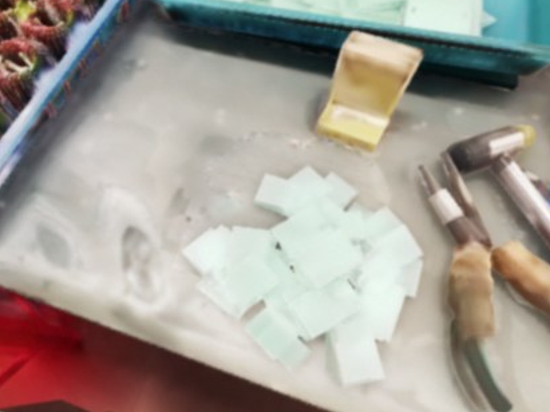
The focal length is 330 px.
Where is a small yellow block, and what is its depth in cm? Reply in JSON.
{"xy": [360, 105], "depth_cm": 25.2}
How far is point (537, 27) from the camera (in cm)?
26.8
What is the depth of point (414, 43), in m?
0.246
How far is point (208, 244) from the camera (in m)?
0.220
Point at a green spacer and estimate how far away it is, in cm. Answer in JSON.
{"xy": [320, 264], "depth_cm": 20.0}
